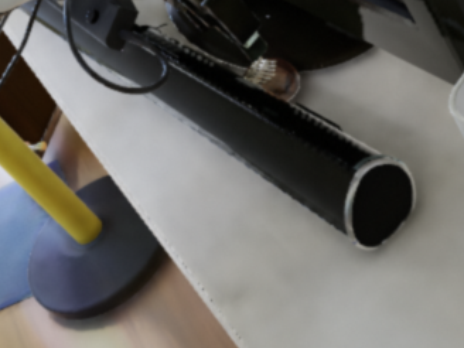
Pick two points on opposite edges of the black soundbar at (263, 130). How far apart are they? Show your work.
Physical size ≈ 7.4 cm
Endpoints: (241, 162), (285, 100)
Apparent size = sqrt((285 - 241)^2 + (162 - 100)^2) = 76 px
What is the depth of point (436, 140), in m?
0.817
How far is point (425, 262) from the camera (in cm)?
73.9
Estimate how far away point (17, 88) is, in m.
2.204
